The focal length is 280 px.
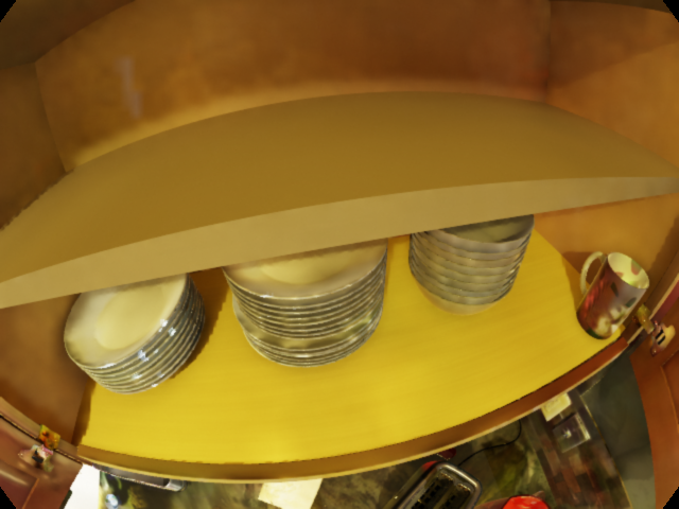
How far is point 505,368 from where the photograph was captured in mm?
293

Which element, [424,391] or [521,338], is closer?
[424,391]

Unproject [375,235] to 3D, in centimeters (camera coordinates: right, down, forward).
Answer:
(1.4, -0.7, 10.9)

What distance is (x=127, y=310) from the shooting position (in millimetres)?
331

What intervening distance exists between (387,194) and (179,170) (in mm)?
133

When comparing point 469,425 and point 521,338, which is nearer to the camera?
point 469,425

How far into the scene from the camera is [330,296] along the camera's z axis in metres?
0.261

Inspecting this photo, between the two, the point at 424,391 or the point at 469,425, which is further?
the point at 424,391

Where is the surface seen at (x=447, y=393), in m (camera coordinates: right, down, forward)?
(0.124, 0.160, 0.282)

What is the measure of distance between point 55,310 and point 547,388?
0.686m

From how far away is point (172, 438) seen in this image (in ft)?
0.813

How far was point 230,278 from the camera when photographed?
258mm

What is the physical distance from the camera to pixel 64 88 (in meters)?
0.230

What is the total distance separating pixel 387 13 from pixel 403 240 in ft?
1.261

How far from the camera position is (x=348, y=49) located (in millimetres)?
312

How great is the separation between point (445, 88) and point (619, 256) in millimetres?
372

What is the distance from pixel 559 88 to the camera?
339 millimetres
